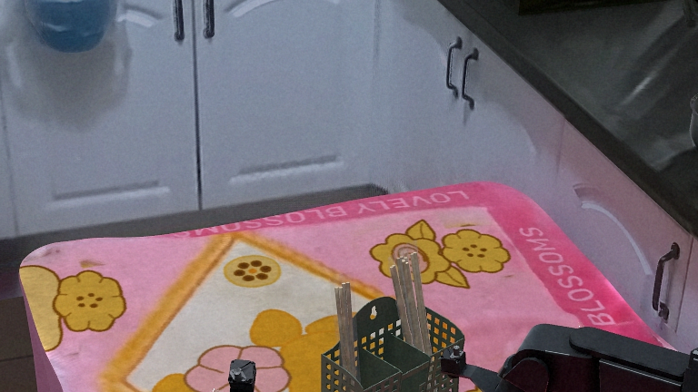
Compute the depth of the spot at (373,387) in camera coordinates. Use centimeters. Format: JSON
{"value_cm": 168}
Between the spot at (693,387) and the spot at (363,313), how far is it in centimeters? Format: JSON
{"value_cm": 45}
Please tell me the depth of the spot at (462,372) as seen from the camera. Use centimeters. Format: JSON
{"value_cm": 168}
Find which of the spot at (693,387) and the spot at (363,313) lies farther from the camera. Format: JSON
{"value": "spot at (363,313)"}
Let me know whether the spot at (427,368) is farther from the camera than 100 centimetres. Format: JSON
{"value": true}
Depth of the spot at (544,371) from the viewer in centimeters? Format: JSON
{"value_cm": 158}
